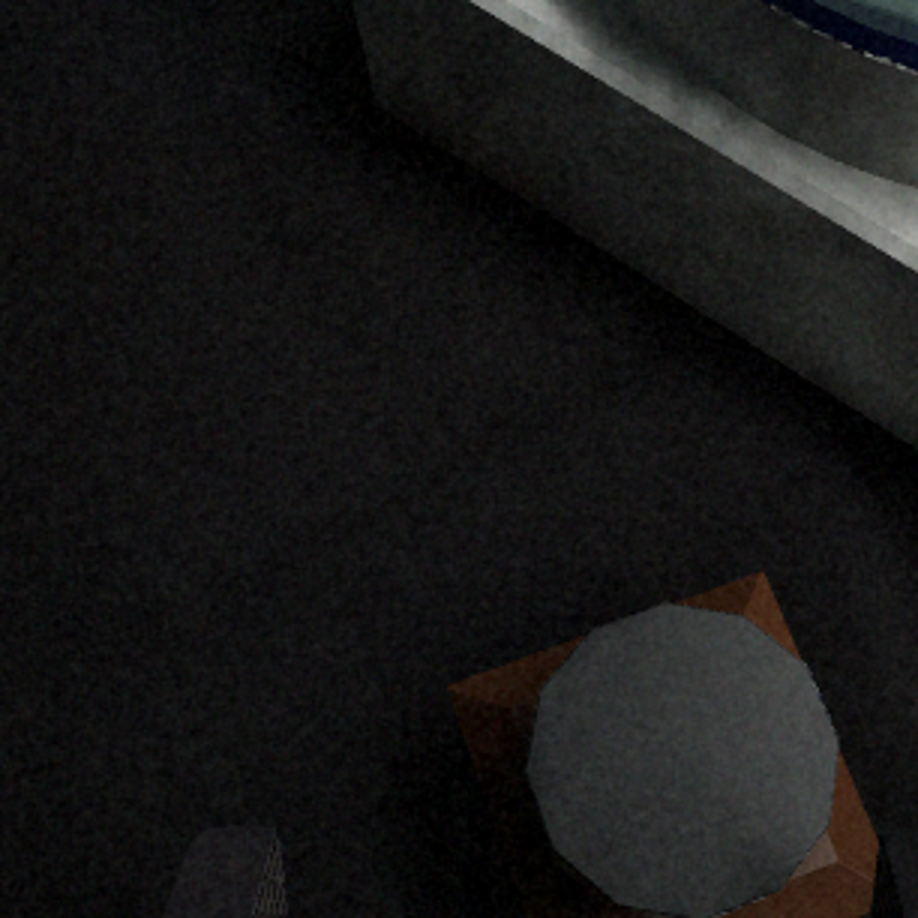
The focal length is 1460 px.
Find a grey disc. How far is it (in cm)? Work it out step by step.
Position in the image: (697, 751)
Edges: (627, 615), (737, 908)
Span in the image = √((737 − 627)² + (908 − 615)²) = 313 px
True span ≈ 3.4 cm
Depth = focal length × true span / span in the image = 1460 × 3.4 / 313 = 15.9 cm
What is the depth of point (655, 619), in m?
0.168
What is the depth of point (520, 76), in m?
0.225
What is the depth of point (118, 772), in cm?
23.0
